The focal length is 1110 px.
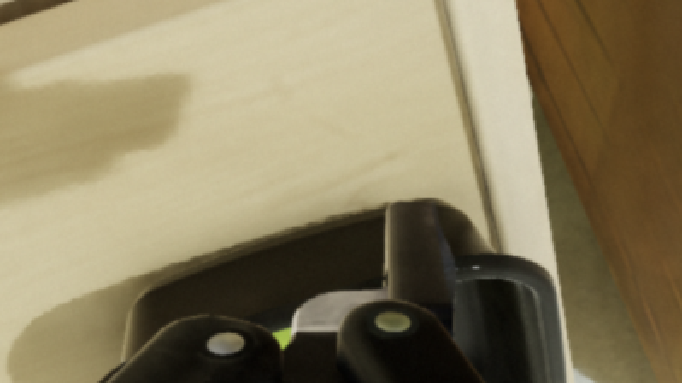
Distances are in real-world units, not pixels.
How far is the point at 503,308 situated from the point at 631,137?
0.844 ft

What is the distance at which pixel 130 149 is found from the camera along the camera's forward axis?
30.9 cm

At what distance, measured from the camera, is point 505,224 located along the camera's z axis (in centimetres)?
37.5

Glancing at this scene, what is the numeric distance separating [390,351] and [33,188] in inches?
8.43

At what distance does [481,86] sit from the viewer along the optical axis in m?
0.317

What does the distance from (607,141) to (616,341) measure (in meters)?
0.177

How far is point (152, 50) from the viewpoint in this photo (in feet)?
0.928

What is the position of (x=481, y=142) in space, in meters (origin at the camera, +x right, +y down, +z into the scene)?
(0.043, -0.015, 0.337)

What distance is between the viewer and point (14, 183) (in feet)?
1.014

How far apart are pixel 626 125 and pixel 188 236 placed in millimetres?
338

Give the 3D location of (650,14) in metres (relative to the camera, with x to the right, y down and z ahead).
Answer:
(0.141, -0.081, 0.502)

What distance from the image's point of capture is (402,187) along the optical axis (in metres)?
0.352

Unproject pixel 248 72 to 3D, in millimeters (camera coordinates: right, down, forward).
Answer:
(-25, -32, 297)

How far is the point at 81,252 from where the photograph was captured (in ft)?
1.113

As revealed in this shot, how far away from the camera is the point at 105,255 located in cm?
34.3

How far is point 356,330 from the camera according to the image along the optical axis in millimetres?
123
